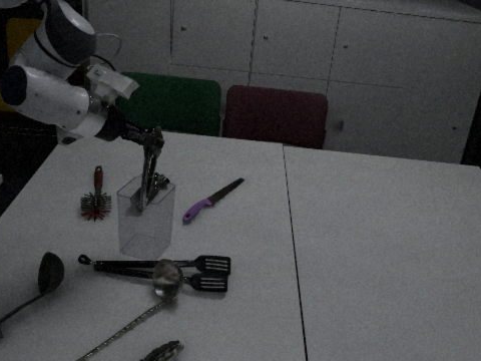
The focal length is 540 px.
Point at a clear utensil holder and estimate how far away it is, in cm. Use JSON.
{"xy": [145, 239], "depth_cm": 124.4}
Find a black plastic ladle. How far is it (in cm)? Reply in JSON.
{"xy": [55, 272], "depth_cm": 109.2}
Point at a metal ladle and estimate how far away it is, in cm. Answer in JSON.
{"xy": [173, 286], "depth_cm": 118.2}
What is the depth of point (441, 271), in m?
1.39
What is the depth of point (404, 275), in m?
1.36
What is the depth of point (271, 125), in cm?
251.4
